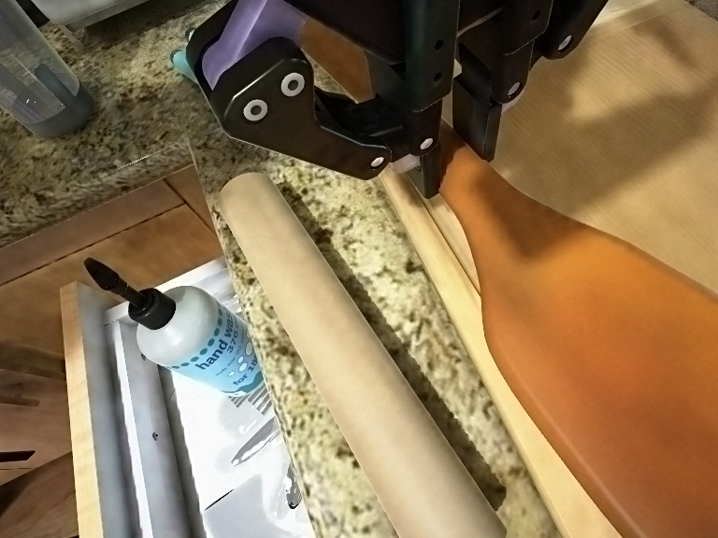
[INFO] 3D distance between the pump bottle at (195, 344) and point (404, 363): 15.8 centimetres
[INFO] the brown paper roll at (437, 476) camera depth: 18.3 centimetres
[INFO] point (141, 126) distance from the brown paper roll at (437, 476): 42.6 centimetres
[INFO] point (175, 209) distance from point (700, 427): 52.2 centimetres
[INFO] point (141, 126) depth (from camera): 39.7 centimetres
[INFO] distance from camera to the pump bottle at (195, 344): 28.5 centimetres
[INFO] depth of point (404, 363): 25.5 centimetres
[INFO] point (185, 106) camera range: 40.2 centimetres
